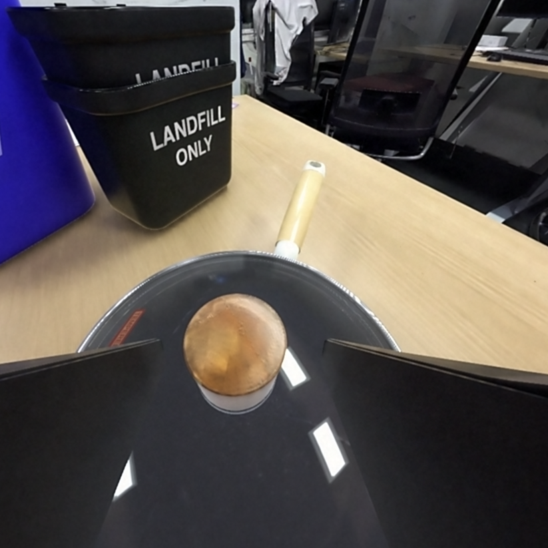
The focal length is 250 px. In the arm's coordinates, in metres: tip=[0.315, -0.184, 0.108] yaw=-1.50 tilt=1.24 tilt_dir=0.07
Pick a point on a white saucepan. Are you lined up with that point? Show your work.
White saucepan: at (297, 225)
Where the gripper would land if lowered straight down: (243, 365)
Gap right in the picture ≈ 0.046 m
Gap up in the picture ≈ 0.120 m
Picture right, in the arm's axes = (cos(yaw), sin(yaw)) = (cos(-1.50), sin(-1.50)) = (0.071, -0.997)
Picture up, in the arm's axes = (-sin(yaw), cos(yaw)) = (0.997, 0.071)
Move = gap right * picture right + gap up * picture up = 0.046 * (0.071, -0.997) + 0.120 * (0.997, 0.071) = (0.123, -0.037) m
Target = tip + move = (0.315, -0.184) + (0.123, -0.037) = (0.438, -0.221) m
Distance to move = sqrt(0.123^2 + (-0.037)^2) = 0.128 m
Lined up (within 0.02 m)? 0.128 >= 0.02, so no
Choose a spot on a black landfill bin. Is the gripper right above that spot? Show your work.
Black landfill bin: at (166, 34)
Where the gripper would land if lowered straight down: (243, 365)
Gap right in the picture ≈ -0.065 m
Gap up in the picture ≈ 0.230 m
Picture right, in the arm's axes = (cos(yaw), sin(yaw)) = (cos(-1.50), sin(-1.50)) = (0.071, -0.997)
Picture up, in the arm's axes = (-sin(yaw), cos(yaw)) = (0.997, 0.071)
Move = gap right * picture right + gap up * picture up = -0.065 * (0.071, -0.997) + 0.230 * (0.997, 0.071) = (0.225, 0.081) m
Target = tip + move = (0.315, -0.184) + (0.225, 0.081) = (0.540, -0.103) m
Distance to move = sqrt(0.225^2 + 0.081^2) = 0.239 m
Lined up (within 0.02 m)? 0.239 >= 0.02, so no
